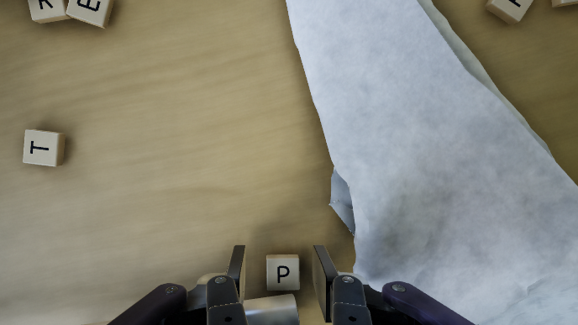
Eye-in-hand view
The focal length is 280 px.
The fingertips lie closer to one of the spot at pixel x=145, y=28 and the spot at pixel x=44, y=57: the spot at pixel x=145, y=28.
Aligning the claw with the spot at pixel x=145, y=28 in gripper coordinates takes 76 mm left and 133 mm up.
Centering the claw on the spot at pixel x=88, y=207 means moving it 112 mm left and 30 mm up.
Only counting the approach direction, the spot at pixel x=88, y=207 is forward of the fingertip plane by 6 mm.
